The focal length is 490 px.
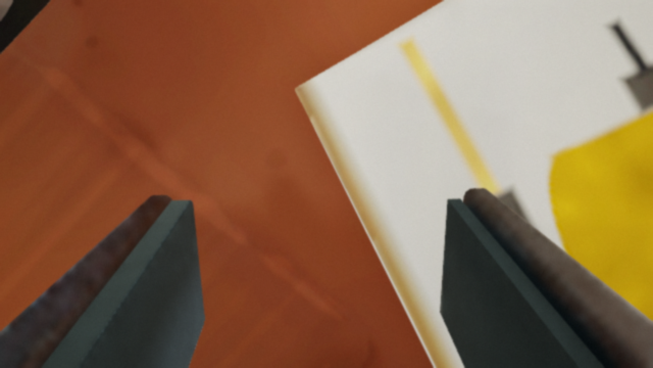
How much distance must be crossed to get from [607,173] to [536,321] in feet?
0.231

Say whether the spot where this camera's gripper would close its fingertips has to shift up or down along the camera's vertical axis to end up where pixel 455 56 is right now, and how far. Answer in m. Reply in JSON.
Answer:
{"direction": "up", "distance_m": 0.041}

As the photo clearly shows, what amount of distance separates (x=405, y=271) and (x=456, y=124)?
34mm

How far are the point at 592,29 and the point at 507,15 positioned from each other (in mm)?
18

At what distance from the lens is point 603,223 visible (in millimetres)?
102

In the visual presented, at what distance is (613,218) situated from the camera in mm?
102

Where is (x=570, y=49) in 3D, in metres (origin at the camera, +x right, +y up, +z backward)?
(0.052, 0.029, -0.106)

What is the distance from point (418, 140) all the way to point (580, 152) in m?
0.034

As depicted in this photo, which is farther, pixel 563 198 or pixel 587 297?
pixel 563 198

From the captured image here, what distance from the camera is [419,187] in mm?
110

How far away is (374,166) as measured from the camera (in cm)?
11.2

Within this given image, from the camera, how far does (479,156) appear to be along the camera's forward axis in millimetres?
108

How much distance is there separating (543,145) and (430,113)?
0.082 ft

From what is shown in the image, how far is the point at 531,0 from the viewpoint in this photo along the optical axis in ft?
0.355

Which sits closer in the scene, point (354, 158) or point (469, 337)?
point (469, 337)

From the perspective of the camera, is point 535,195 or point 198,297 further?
point 535,195

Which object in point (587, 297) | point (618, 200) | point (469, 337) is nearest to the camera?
point (587, 297)

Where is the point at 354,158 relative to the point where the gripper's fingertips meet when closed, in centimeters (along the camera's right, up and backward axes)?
(0.7, 1.8, -3.4)

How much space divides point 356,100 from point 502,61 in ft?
0.109

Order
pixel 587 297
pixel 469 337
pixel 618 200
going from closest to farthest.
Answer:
pixel 587 297 < pixel 469 337 < pixel 618 200

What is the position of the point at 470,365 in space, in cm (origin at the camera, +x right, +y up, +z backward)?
(1.9, -2.4, -6.6)

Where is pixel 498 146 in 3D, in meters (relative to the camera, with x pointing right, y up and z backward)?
(0.037, 0.008, -0.107)

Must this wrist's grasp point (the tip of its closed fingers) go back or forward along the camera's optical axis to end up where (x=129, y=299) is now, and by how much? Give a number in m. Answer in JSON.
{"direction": "back", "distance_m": 0.031}

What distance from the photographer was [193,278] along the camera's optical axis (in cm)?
7.4

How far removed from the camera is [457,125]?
0.358 feet

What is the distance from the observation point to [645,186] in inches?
4.00

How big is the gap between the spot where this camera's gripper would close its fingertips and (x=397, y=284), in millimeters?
36
